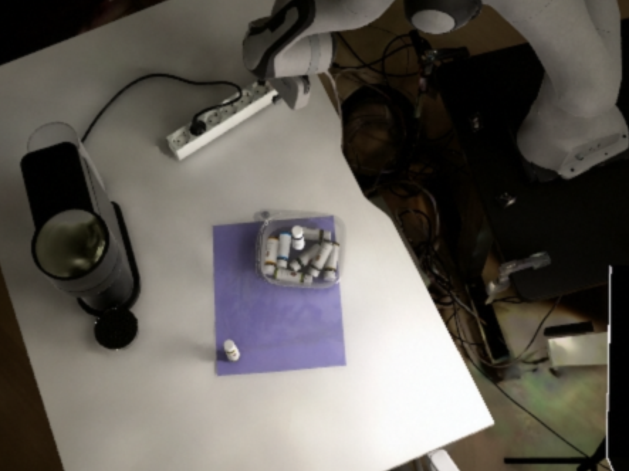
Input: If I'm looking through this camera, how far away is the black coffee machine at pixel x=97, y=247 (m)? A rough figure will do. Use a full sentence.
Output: The black coffee machine at pixel x=97, y=247 has a depth from the camera of 1.7 metres.
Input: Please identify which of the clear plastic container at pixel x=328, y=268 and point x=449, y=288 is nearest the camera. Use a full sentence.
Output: Measured from the camera, the closer of the clear plastic container at pixel x=328, y=268 and point x=449, y=288 is the clear plastic container at pixel x=328, y=268.
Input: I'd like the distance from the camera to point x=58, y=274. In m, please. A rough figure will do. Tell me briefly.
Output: The scene depth at point x=58, y=274 is 1.7 metres.
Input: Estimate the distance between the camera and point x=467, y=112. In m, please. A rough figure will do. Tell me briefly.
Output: From the lens, point x=467, y=112 is about 2.1 metres away.
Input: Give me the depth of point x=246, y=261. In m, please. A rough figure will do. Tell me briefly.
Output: The photo places point x=246, y=261 at a depth of 2.0 metres.
